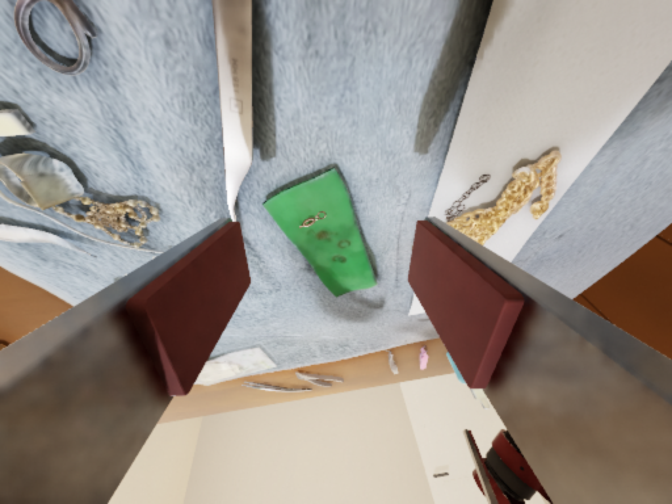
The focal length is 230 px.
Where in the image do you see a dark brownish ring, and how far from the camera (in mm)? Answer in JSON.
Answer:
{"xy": [22, 8], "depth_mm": 56}

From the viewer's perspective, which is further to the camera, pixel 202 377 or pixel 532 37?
pixel 202 377

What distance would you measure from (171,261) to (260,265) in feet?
0.303

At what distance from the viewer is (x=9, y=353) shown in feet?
0.083

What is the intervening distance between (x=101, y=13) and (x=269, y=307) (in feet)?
0.483

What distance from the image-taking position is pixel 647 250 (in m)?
1.046

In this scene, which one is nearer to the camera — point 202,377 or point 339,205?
point 339,205

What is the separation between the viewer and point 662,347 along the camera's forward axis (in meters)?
1.054

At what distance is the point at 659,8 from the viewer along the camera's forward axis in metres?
0.071

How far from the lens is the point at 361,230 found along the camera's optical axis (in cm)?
12.9

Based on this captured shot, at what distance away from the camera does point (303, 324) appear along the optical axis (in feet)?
0.646

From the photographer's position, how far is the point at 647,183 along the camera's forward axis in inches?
5.13

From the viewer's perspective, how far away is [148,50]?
6.7cm

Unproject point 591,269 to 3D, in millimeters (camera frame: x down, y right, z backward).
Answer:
(15, 220, -195)

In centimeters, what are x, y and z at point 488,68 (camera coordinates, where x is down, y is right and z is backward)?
(-6.3, 5.3, -7.8)

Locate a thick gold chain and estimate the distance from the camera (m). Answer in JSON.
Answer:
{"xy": [512, 201], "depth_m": 0.114}

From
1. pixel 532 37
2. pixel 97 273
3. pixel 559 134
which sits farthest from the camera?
pixel 97 273

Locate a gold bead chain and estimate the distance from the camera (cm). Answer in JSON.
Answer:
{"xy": [112, 219], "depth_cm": 10.0}

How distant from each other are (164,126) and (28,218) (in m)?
0.081

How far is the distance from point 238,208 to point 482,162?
116 mm
